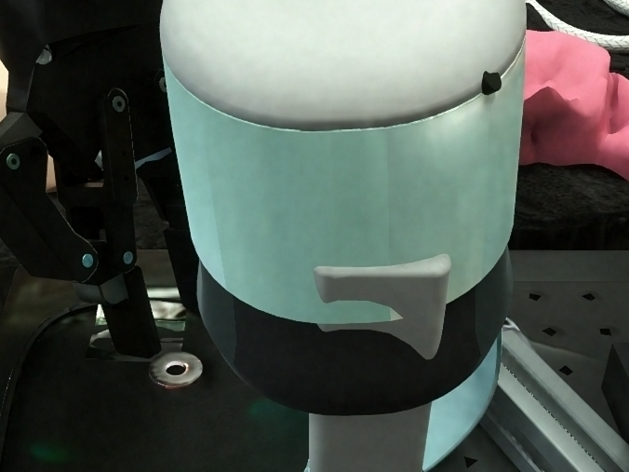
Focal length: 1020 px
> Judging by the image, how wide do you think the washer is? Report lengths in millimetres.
22
